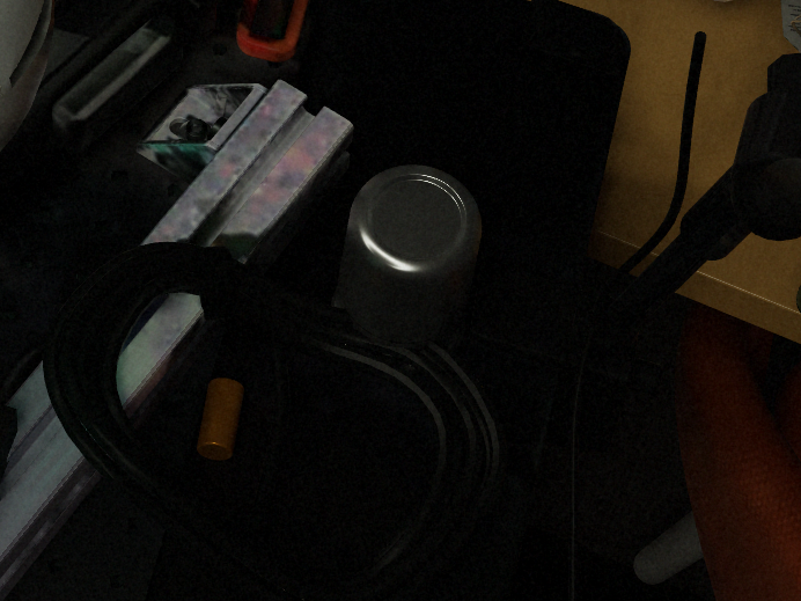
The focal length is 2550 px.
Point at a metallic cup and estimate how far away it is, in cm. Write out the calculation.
Location: (408, 270)
Edges: (392, 347), (424, 165)
Size in the image = sqrt((424 - 392)^2 + (347 - 165)^2) = 185 px
Physical size: about 7.9 cm
Distance from the camera = focal length * physical size / size in the image = 2550 * 7.9 / 185 = 108.9 cm
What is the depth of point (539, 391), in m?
1.07
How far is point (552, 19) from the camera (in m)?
1.17
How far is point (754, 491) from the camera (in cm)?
134.9
